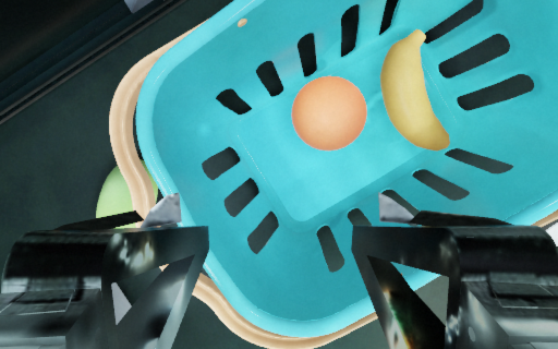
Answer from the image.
- The orange fruit: offset from the fingertips, in the hand frame?
- Right: 3.7 centimetres / up: 4.2 centimetres / forward: 14.6 centimetres.
- From the tips of the fingers, how far is it to the yellow banana?
- ~20.0 centimetres.
- closer to the fingers: the point at (209, 111) or the point at (542, 127)
- The point at (209, 111).
- What's the lateral misalignment of the point at (250, 33) relative to the jaws?
- Left: 1.8 centimetres.
- How far is it, along the gripper's heading, from the fingertips to the point at (250, 33)?
- ~9.6 centimetres.
